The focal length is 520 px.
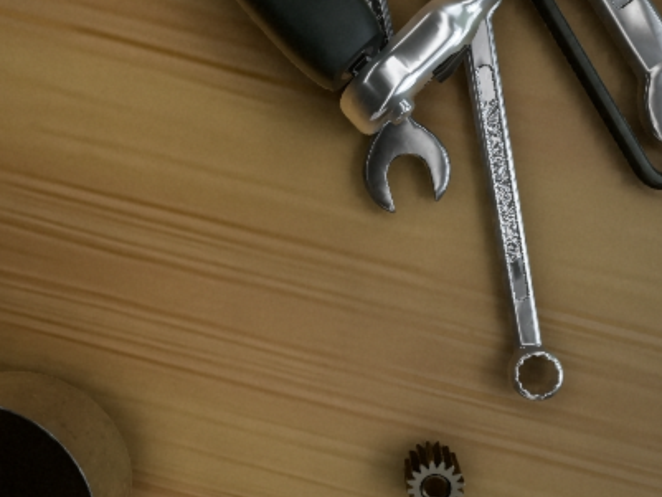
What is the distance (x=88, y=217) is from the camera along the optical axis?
0.563ft

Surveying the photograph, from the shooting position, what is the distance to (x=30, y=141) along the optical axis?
6.67 inches

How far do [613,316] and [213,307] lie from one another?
130mm

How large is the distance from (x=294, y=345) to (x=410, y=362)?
3.9 centimetres

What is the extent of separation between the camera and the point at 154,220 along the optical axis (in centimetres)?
17.0

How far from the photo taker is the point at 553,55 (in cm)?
15.3

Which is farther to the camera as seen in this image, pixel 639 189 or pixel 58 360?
pixel 58 360

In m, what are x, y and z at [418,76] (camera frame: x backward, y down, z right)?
(-0.131, -0.043, 0.022)

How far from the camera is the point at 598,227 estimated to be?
159 mm

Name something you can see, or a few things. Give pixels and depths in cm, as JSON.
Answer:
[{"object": "combination wrench", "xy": [520, 321], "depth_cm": 16.0}, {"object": "red handled ratchet wrench", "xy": [449, 20], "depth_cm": 12.9}, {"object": "open ended wrench", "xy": [639, 33], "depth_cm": 14.5}]

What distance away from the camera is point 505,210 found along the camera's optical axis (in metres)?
0.156

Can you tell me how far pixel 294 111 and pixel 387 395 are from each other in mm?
97

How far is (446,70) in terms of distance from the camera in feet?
0.444

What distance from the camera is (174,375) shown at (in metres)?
0.177

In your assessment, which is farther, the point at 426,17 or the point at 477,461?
the point at 477,461

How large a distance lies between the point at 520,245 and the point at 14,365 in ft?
0.568

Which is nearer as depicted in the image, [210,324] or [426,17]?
[426,17]

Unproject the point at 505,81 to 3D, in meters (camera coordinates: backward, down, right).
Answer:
(-0.155, -0.050, 0.053)
